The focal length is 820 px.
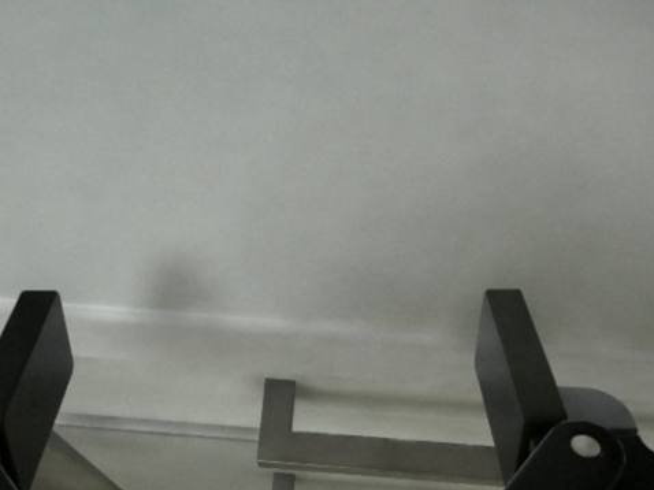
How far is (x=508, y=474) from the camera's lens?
147 mm

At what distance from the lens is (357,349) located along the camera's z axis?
220 mm

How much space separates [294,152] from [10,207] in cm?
8.0

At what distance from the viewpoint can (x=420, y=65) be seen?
249 mm

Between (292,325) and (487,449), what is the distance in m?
0.132

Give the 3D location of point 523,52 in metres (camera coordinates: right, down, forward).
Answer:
(0.060, -0.059, 0.252)

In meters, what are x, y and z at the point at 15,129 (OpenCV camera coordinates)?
(-0.090, -0.033, 0.236)

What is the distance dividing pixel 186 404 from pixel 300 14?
0.189 m

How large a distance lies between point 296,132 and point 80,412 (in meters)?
0.224

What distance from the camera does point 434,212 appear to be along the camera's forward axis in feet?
0.744

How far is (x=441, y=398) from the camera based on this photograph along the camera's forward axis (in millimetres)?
330

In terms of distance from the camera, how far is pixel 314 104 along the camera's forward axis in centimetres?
24.2

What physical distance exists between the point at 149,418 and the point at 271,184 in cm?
20.6

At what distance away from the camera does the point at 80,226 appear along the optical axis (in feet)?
0.730

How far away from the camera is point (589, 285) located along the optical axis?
21.8cm

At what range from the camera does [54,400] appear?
16.0 centimetres

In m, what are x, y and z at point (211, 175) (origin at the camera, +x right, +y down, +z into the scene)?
(-0.033, -0.019, 0.230)

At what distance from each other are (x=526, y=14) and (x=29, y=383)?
18.8cm

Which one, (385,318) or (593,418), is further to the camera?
(385,318)

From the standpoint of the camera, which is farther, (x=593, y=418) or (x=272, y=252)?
(x=272, y=252)

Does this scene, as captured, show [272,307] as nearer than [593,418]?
No
